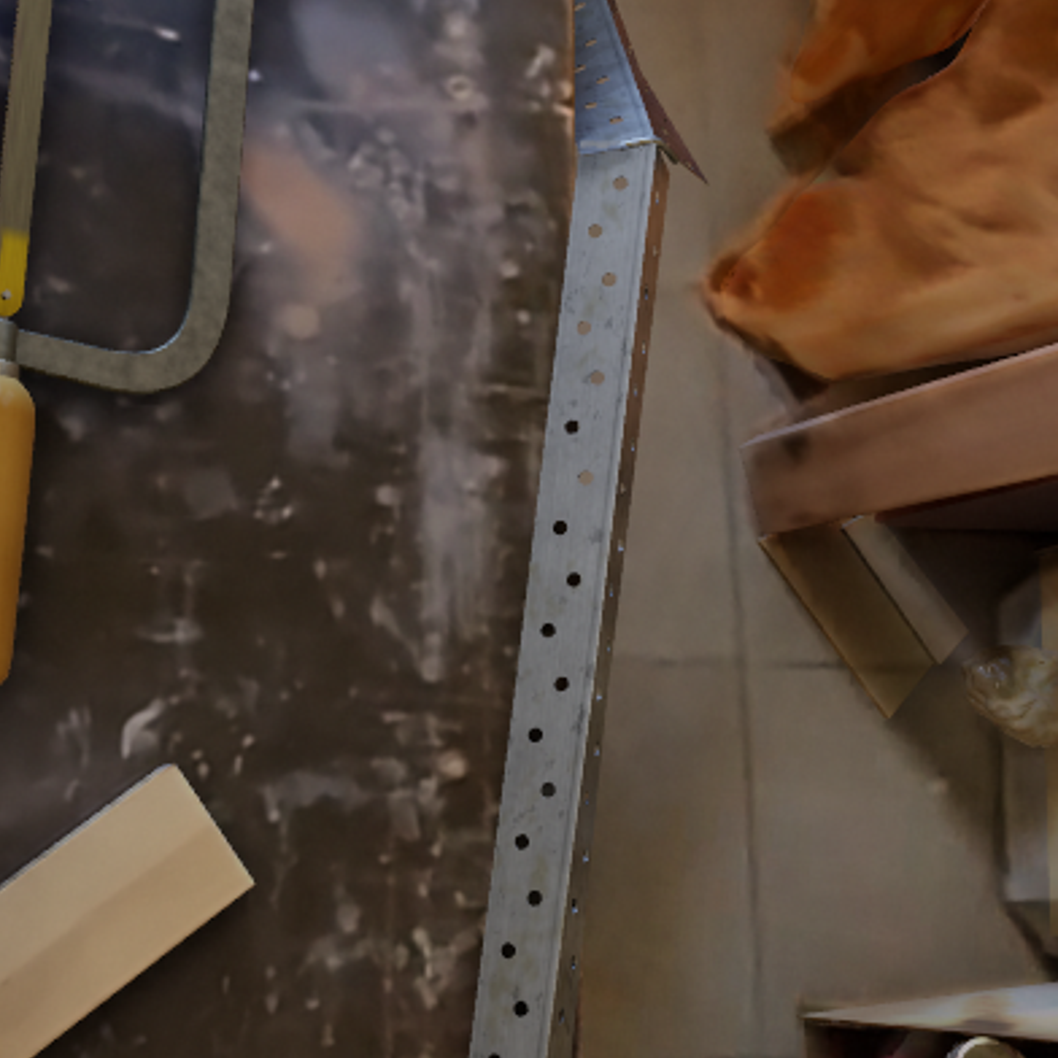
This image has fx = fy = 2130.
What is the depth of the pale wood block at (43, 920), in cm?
73.3
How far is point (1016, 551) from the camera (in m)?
1.869
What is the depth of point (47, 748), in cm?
75.7
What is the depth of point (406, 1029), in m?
0.777
